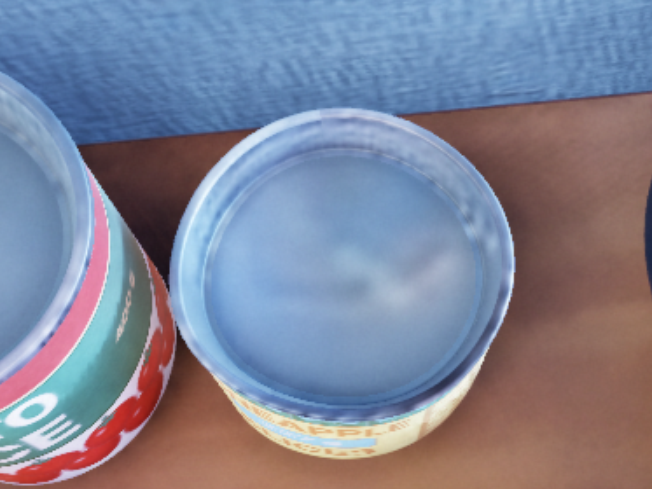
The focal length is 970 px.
What distance separates the point at (46, 444) from the camera (millimetres)? Leave out the unit.
193

More than 410 mm between the camera and the point at (56, 472)?
No.

Camera-wise, the point at (196, 278) or the point at (205, 454), which is closer?
point at (196, 278)

For the log: distance between the point at (56, 472) and the point at (152, 381) (millimetres)? Leave out the unit.
29

